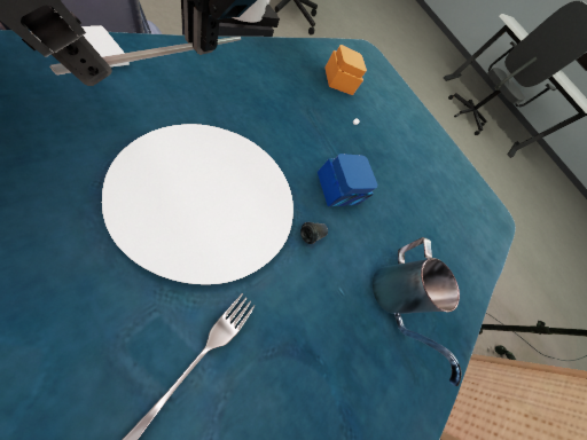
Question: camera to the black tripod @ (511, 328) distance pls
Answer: 801 millimetres

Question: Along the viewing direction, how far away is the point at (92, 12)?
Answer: 380 millimetres

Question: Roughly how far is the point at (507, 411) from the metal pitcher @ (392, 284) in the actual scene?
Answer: 1053 millimetres

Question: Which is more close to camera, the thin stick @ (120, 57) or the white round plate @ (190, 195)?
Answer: the thin stick

